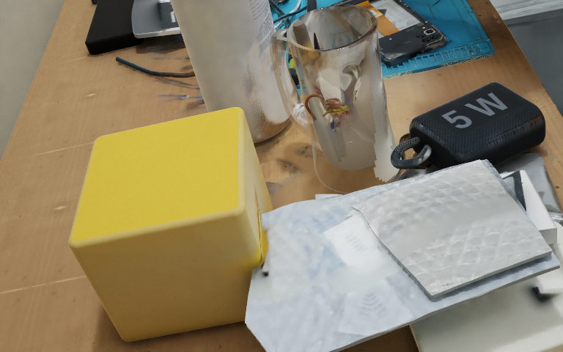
the plastic bag near column 317, row 248 vs the black speaker near column 476, row 132, which is further away
=> black speaker
the point at column 49, row 264 vs the opened black phone near column 429, row 32, which is further away
=> opened black phone near column 429, row 32
the point at column 82, row 342 vs the point at column 438, row 97, which is further away
=> point at column 438, row 97
the point at column 130, row 149 vs the point at column 300, row 334, which is further away
=> point at column 130, row 149
